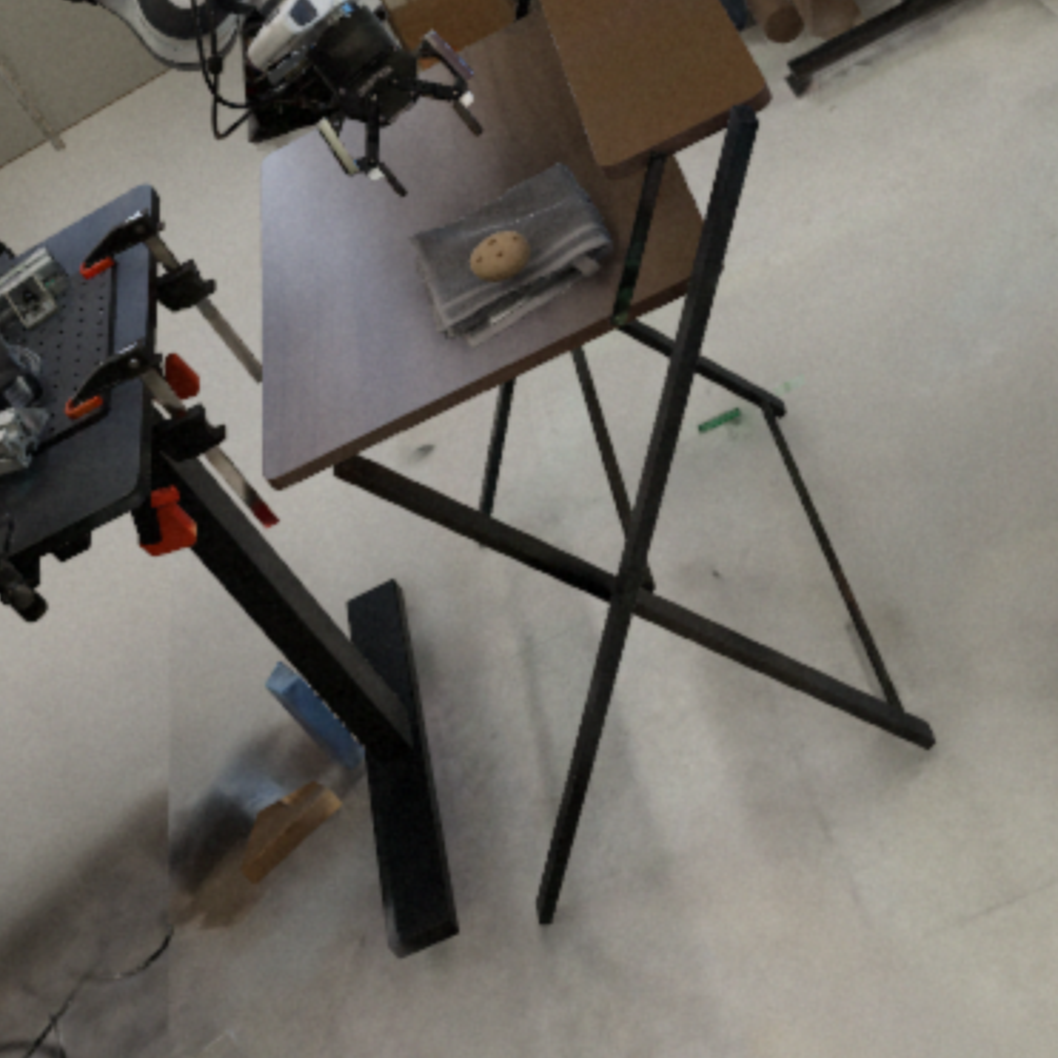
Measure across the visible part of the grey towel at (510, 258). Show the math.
True span ≈ 18.4 cm
Edges: (428, 300), (600, 213)
Span in the image = √((600 - 428)² + (300 - 213)²) = 193 px
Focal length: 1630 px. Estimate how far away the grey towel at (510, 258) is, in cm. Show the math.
Distance = focal length · true span / span in the image = 1630 · 18.4 / 193 = 155.4 cm
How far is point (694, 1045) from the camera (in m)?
1.66
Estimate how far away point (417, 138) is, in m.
1.80
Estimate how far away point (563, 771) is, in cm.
199.5
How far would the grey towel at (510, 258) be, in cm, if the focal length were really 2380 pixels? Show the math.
Distance = focal length · true span / span in the image = 2380 · 18.4 / 193 = 226.9 cm
